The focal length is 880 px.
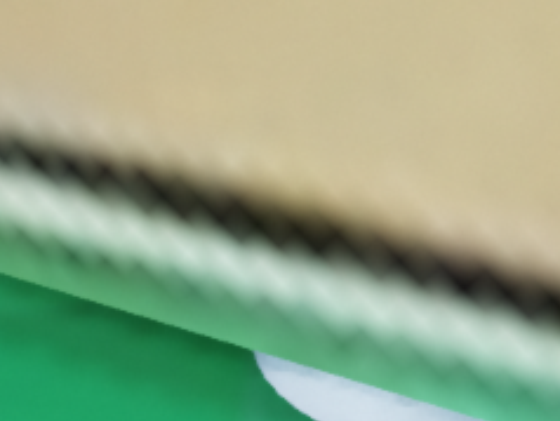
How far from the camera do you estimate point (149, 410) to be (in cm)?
13.1

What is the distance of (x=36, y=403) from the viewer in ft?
0.428

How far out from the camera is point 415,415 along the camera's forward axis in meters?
0.122

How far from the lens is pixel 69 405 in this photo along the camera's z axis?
131 mm

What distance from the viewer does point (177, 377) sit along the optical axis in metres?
0.138

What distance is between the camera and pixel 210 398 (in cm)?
13.4

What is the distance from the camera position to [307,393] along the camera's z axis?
0.424ft

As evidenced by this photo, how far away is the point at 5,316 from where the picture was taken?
0.150 m

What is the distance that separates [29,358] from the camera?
140 millimetres
